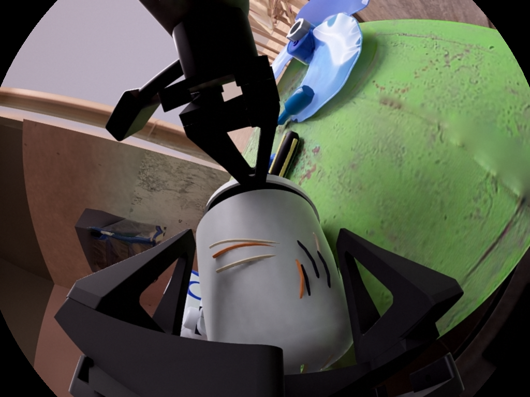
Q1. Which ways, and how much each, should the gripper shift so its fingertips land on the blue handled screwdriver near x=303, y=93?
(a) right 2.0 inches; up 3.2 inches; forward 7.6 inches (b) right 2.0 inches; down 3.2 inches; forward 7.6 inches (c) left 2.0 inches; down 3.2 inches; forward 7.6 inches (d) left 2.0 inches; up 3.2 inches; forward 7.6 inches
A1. (a) right 2.0 inches; up 3.2 inches; forward 7.6 inches

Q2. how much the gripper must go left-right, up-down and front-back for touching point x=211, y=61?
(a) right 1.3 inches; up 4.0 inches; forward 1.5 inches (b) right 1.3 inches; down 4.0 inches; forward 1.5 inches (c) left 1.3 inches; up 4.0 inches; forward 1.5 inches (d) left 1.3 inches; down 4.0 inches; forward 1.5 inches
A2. (c) left 1.3 inches; up 4.0 inches; forward 1.5 inches

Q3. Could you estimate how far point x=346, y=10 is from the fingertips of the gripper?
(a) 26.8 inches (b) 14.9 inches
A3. (b) 14.9 inches

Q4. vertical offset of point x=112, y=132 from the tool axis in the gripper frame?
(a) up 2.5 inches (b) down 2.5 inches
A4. (a) up 2.5 inches

